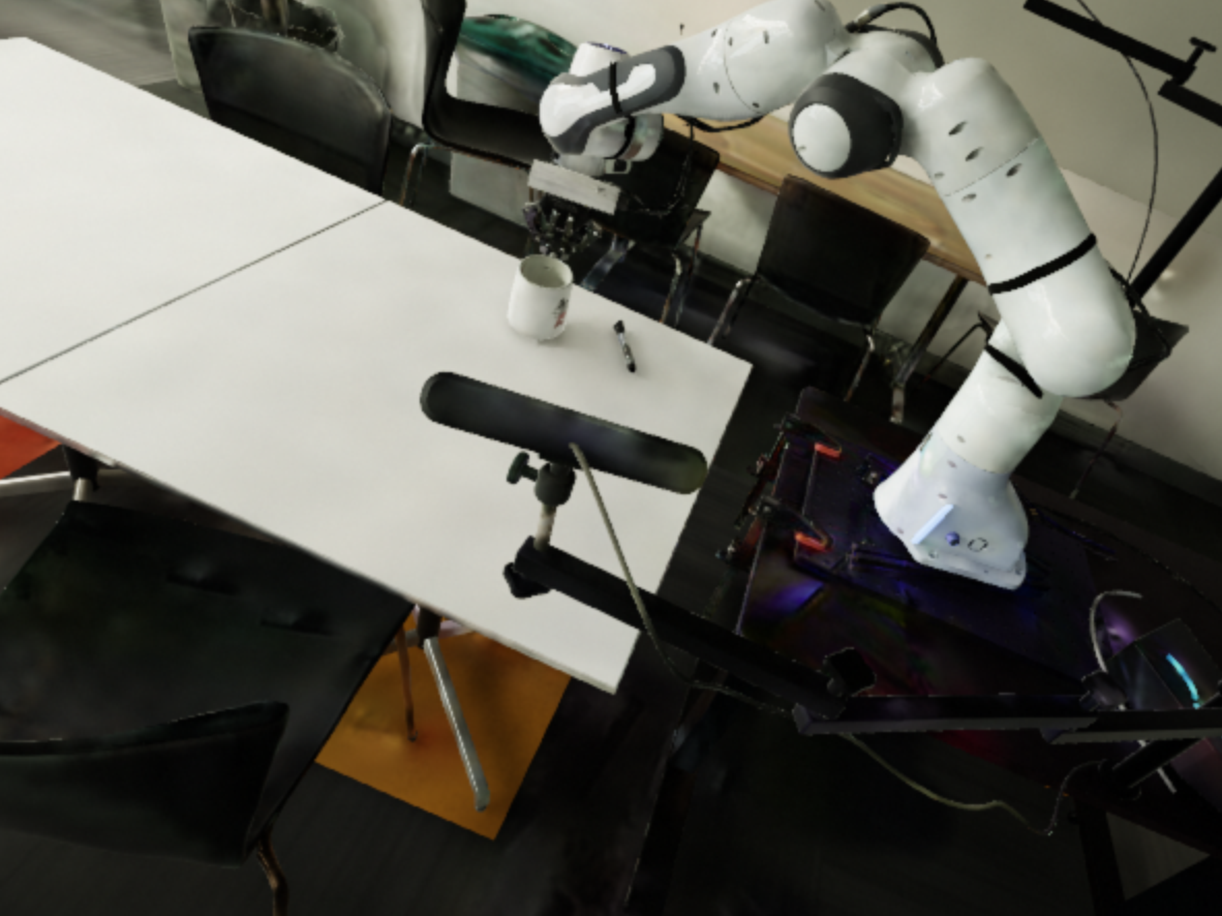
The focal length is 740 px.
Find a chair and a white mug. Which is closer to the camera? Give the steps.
Chair: at (40, 730), depth ≈ 84.7 cm
White mug: at (534, 311), depth ≈ 117.0 cm
Depths: 84.7 < 117.0
Closer: chair
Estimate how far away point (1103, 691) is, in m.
0.567
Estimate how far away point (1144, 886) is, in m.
1.686
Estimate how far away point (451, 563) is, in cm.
83.5
